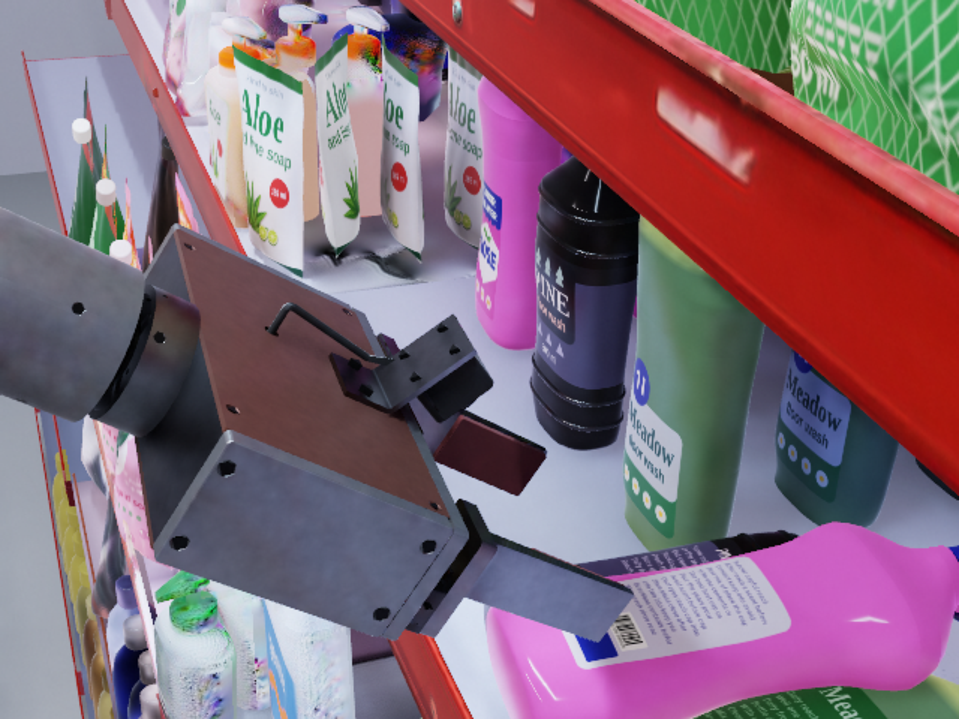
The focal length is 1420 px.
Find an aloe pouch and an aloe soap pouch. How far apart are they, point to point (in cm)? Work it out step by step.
Aloe pouch: pixel (345, 183), depth ≈ 102.8 cm
Aloe soap pouch: pixel (276, 179), depth ≈ 98.5 cm
Offset across the image ≈ 4.4 cm
Depth offset = 102.8 - 98.5 = 4.3 cm
Straight-line distance = √(offset across the image² + depth offset²) = √(4.4² + 4.3²) = 6.2 cm
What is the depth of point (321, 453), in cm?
41.2
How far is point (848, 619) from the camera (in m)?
0.565
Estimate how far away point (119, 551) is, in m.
1.516
